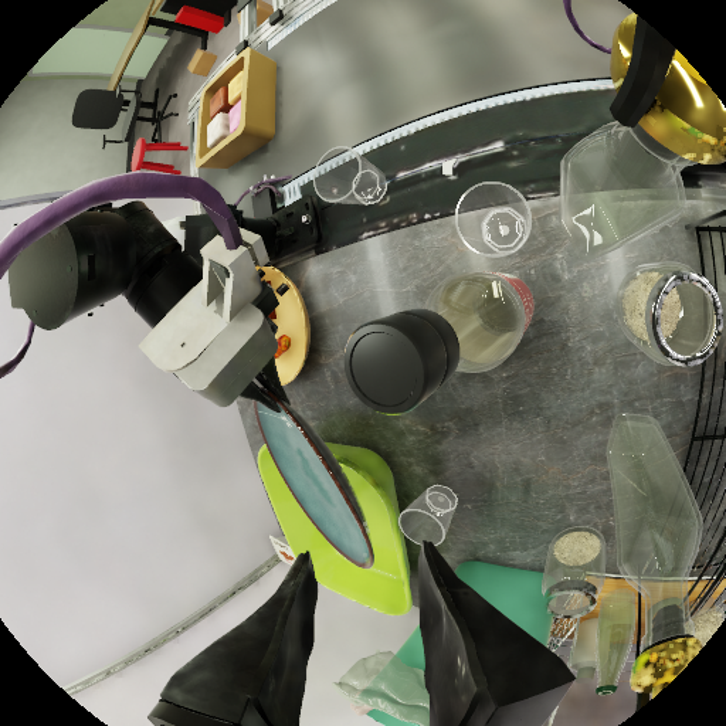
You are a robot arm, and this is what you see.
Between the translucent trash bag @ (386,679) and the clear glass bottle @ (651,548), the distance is 0.298 meters.
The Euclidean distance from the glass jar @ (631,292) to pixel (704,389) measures 0.163 meters.
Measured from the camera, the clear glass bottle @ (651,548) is 0.095 meters away.
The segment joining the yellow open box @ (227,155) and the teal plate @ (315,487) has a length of 0.546 meters.
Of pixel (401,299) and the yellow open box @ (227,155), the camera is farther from the yellow open box @ (227,155).
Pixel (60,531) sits 0.312 meters from the camera.
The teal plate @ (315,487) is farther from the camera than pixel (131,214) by 0.188 meters.
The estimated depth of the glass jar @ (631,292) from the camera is 0.167 meters.
